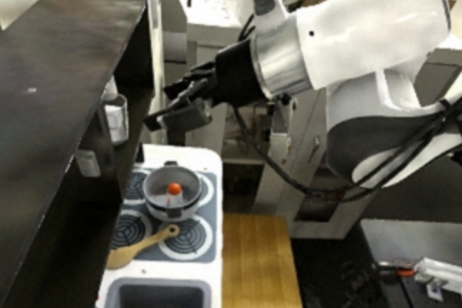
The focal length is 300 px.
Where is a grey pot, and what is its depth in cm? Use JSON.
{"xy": [163, 177], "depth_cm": 70.2}
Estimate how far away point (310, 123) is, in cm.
113.9
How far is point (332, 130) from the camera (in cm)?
34.3
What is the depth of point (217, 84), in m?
0.37
